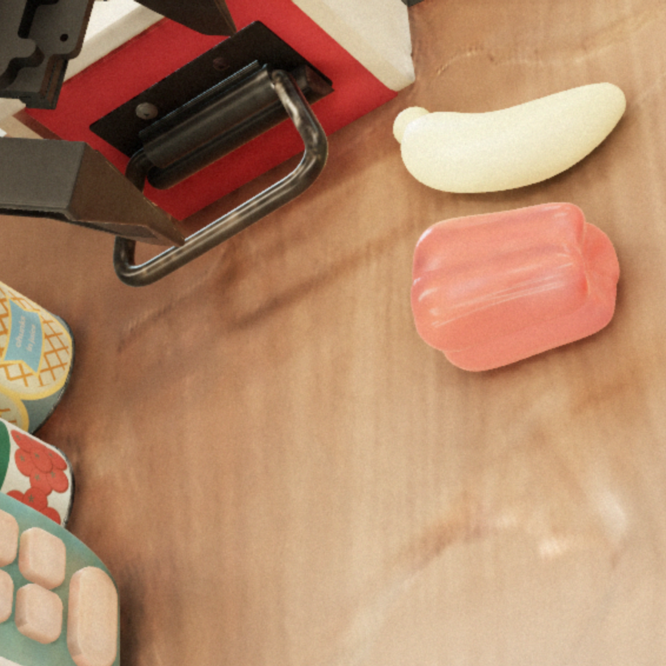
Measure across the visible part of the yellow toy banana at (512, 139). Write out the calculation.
Actual span: about 2.7 cm
Edge pixels: (508, 108), (518, 186)
Apparent span = sqrt((518 - 508)^2 + (186 - 108)^2) = 79 px
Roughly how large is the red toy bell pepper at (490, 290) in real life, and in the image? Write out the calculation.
Actual span: about 6.6 cm
Edge pixels: (410, 303), (618, 270)
Apparent span = sqrt((618 - 410)^2 + (303 - 270)^2) = 211 px
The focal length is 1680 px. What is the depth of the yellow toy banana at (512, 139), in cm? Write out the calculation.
Depth = focal length * actual span / apparent span = 1680 * 2.7 / 79 = 57.4 cm
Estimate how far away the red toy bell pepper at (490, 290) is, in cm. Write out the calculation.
Depth = focal length * actual span / apparent span = 1680 * 6.6 / 211 = 52.5 cm
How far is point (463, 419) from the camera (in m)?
0.549
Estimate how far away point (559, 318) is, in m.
0.517
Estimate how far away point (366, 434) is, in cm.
57.3
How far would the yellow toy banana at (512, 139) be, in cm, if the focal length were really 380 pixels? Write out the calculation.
Depth = focal length * actual span / apparent span = 380 * 2.7 / 79 = 13.0 cm
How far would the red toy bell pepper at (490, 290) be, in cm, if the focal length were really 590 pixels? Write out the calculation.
Depth = focal length * actual span / apparent span = 590 * 6.6 / 211 = 18.5 cm
